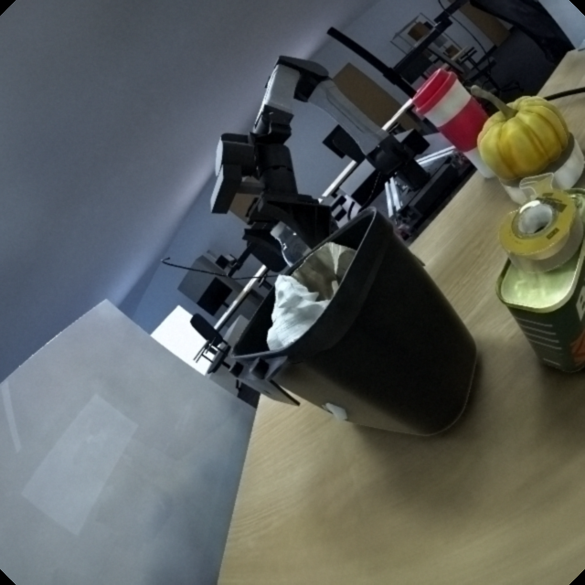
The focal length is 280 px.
* **deeper of the yellow tape dispenser at 557,249 and the black trash bin at 413,341:** black trash bin
* **the yellow pumpkin at 544,135 distance from lens (cm):** 17
* **pixel 411,513 camera depth (cm):** 16
* **distance the yellow pumpkin at 544,135 to the yellow tape dispenser at 557,249 (cm):** 20
* **pixel 171,581 distance from lens (cm):** 21
* **distance camera to pixel 203,385 (cm):** 58
